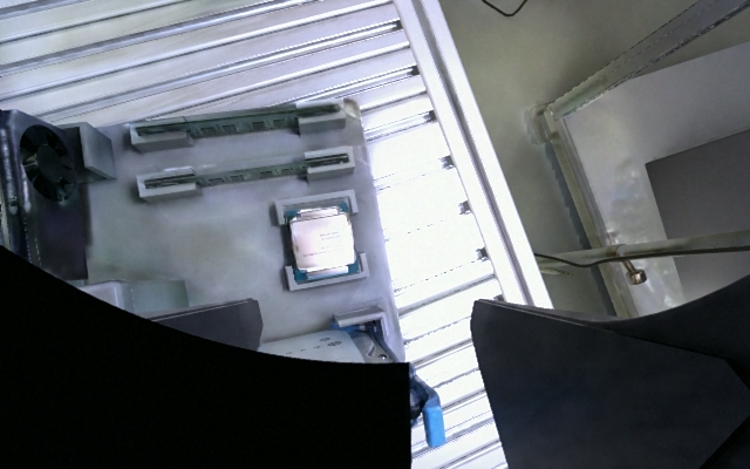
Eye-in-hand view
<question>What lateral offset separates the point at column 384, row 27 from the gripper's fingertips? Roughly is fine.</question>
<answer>0.01 m right, approximately.</answer>
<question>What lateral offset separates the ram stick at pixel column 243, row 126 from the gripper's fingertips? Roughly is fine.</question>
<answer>0.09 m left, approximately.</answer>
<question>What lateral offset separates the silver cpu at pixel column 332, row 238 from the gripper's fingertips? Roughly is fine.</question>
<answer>0.03 m left, approximately.</answer>
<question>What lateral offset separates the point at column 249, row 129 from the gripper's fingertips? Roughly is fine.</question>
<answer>0.09 m left, approximately.</answer>
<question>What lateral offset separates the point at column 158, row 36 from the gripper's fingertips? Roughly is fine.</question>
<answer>0.16 m left, approximately.</answer>
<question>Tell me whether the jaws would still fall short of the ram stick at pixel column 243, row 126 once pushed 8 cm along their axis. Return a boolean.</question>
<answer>true</answer>
